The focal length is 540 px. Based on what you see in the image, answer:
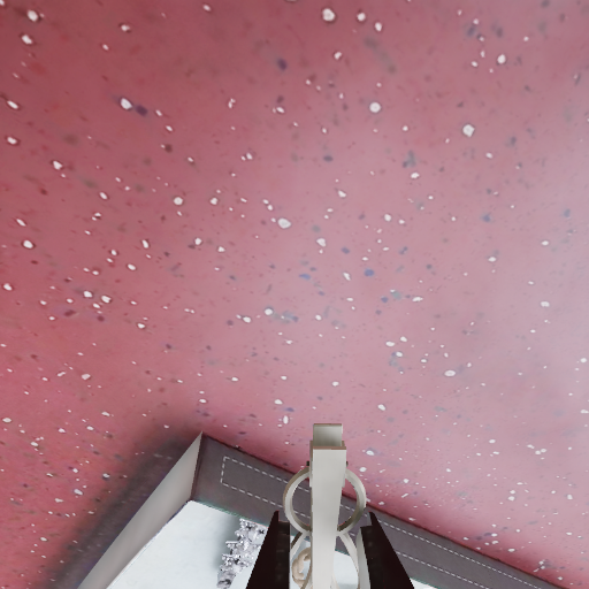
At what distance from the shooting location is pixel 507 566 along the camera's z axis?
1.004 ft

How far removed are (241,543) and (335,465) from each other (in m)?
0.20

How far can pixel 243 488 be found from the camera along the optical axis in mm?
240

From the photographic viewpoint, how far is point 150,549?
298 mm

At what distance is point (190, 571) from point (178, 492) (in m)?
0.10

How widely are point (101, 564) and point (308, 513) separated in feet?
0.42

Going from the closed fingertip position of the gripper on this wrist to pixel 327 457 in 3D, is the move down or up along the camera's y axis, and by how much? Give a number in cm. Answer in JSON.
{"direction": "up", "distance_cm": 1.8}

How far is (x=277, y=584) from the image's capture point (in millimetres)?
97

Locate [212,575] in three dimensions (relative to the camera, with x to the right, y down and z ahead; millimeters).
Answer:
(-47, 162, 313)

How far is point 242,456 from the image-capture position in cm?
25.3

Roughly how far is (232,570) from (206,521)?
2.9 cm

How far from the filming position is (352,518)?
12.1 cm

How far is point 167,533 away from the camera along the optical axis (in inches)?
11.43

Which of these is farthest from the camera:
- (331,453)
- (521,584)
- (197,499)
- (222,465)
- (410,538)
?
(521,584)

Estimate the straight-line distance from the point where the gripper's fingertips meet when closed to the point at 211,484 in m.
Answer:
0.12

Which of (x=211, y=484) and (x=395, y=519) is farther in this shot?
(x=395, y=519)

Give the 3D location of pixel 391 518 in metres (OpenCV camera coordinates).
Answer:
(0.050, 0.116, 0.280)

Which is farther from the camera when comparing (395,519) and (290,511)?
(395,519)

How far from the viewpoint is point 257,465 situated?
25.4cm

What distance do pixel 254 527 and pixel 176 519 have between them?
0.04 metres

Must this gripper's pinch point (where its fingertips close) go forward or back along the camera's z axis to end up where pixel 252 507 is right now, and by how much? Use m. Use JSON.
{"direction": "forward", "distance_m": 0.111}

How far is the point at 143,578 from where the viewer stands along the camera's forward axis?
31.3 centimetres

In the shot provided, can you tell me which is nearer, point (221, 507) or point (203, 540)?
point (221, 507)

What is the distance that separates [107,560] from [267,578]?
0.23 metres

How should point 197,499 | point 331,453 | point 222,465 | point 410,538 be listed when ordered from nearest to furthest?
point 331,453 < point 197,499 < point 222,465 < point 410,538

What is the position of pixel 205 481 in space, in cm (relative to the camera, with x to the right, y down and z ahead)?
(-3.8, 8.0, 23.1)

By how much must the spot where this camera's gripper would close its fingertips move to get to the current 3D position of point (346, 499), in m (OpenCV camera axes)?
(0.020, 0.053, 0.148)
